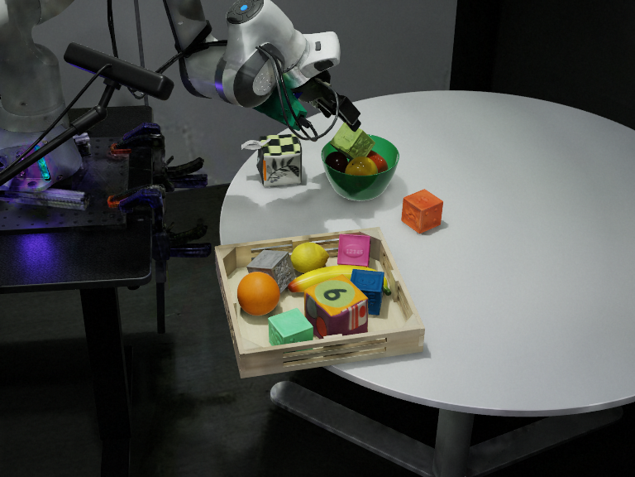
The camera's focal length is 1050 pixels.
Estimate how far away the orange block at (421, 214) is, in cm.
210.0
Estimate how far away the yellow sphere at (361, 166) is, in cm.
202.8
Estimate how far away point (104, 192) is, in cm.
196.5
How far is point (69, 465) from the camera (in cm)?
247.6
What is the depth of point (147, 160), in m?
2.082
